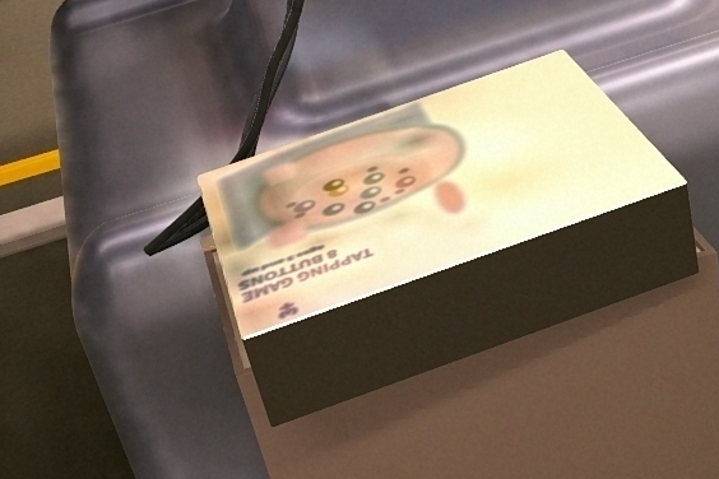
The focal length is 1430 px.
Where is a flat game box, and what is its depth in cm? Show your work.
Pixel: (440, 269)
Edges: (232, 302), (660, 154)
Apparent size = √((660 - 232)² + (302 - 154)²) = 453 px
Actual size ≈ 25.2 cm
Distance from the camera = focal length × actual size / apparent size = 1430 × 25.2 / 453 = 79.5 cm
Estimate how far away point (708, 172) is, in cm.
100.6
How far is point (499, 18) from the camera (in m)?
1.10
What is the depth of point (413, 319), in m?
0.76
